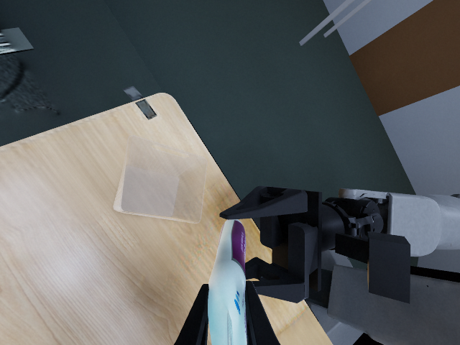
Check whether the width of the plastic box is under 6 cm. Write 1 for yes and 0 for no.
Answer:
0
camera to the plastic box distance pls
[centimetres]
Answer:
approximately 37.2 cm
